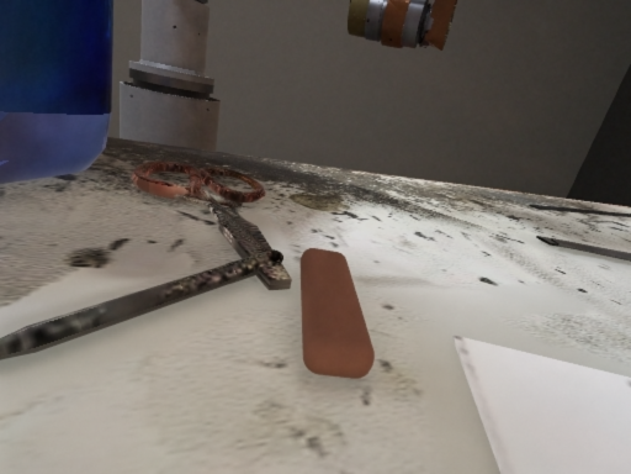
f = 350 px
> Which is further into the scene, the scissors at pixel column 189, row 193 or the dark pen at pixel column 190, row 284?
A: the scissors B: the dark pen
A
> I'd like the distance from the camera to the reddish-brown rounded bar at pixel column 351, row 352.
A: 11.3 centimetres B: 22.6 centimetres
A
> Tell me: the surface at column 611, row 452 or the surface at column 213, row 141, which is nearer the camera?
A: the surface at column 611, row 452 B: the surface at column 213, row 141
A
> What's the distance from my viewpoint to the surface at column 53, row 135?
A: 29.1 centimetres B: 20.4 centimetres
B
> ok so the surface at column 47, row 138 and the surface at column 344, row 272, which one is further away from the camera in this shot
A: the surface at column 47, row 138 B: the surface at column 344, row 272
A
> Quick check: how far is the scissors at pixel column 189, row 193 from the reddish-brown rounded bar at pixel column 351, row 352?
A: 17.5 centimetres B: 9.6 centimetres
A
